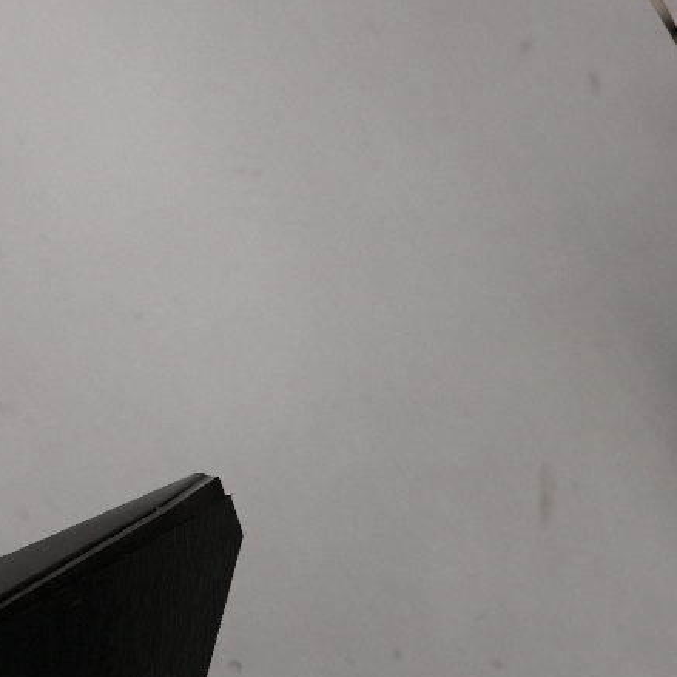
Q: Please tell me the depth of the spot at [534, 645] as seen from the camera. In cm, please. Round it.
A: 27
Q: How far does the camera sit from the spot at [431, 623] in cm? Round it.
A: 27
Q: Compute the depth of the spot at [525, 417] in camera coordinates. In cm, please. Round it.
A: 26
